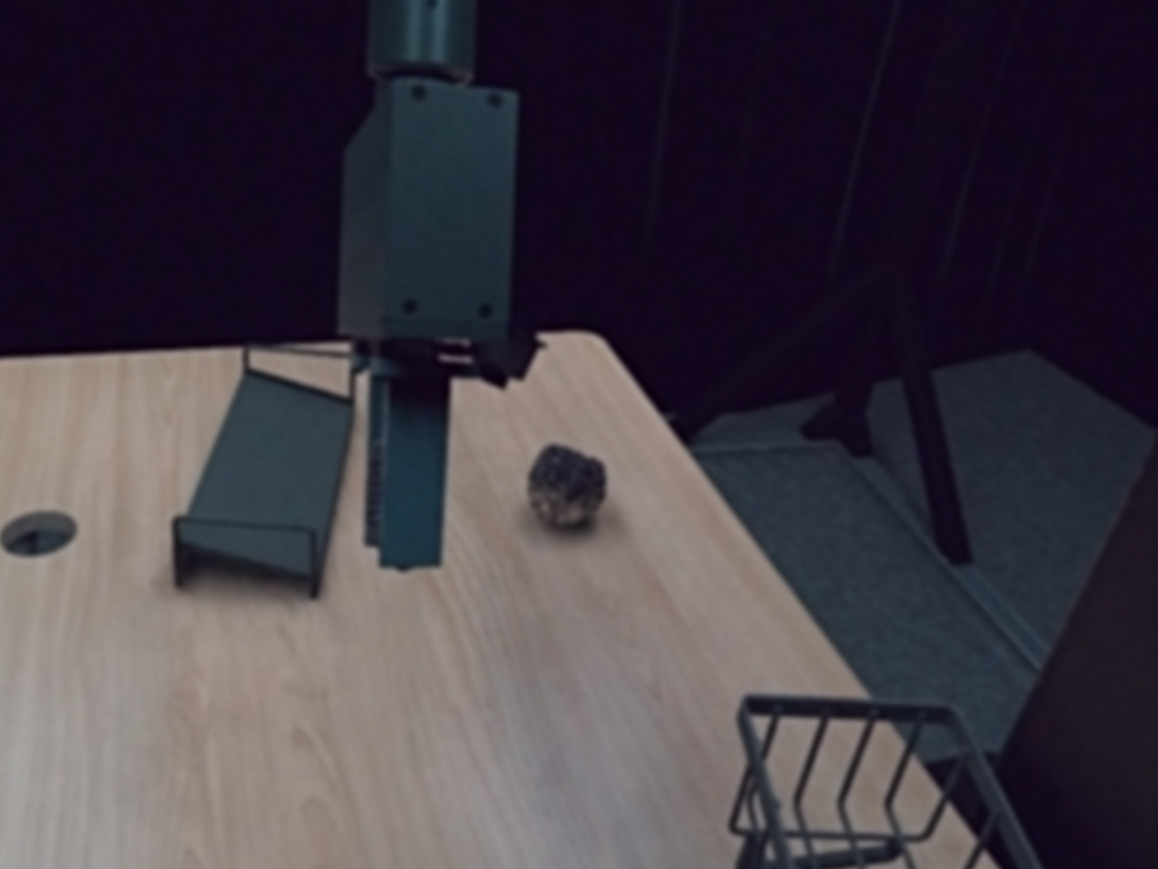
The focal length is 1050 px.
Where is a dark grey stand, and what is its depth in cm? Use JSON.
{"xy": [270, 511], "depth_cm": 74.2}
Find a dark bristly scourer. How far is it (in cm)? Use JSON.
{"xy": [578, 491], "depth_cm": 77.6}
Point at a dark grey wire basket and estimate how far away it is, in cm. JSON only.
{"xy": [861, 708], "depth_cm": 41.2}
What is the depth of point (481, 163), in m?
0.363
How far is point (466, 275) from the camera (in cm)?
36.3
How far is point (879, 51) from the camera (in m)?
1.970
